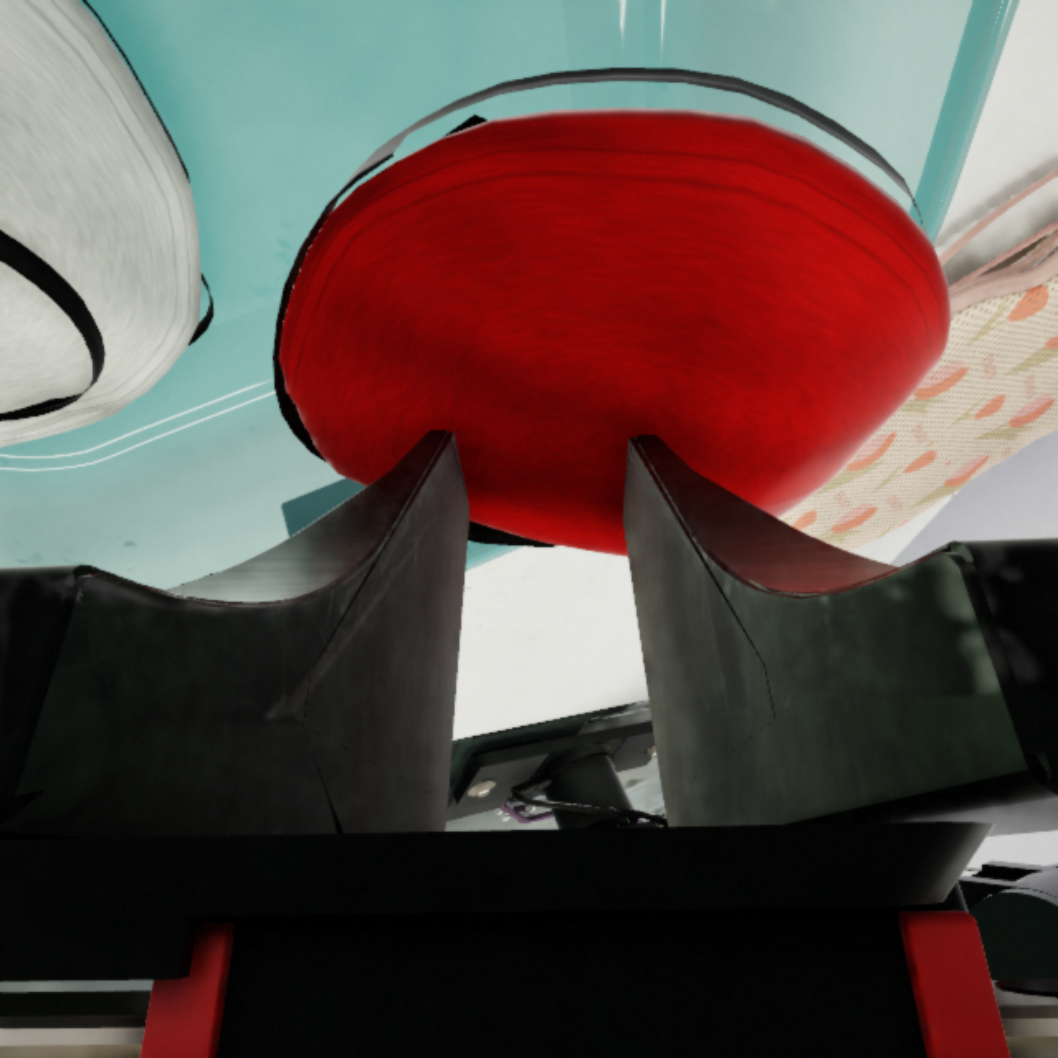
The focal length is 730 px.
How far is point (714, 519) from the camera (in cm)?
8.7
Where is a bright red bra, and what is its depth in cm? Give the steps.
Pixel: (791, 328)
Edges: (287, 278), (948, 340)
Size in pixels = sqrt((948 - 287)**2 + (340 - 278)**2) = 664 px
Physical size ~ 10.4 cm
Depth = focal length * physical size / size in pixels = 730 * 10.4 / 664 = 11.4 cm
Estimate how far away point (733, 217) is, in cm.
9.4
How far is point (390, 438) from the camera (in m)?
0.132
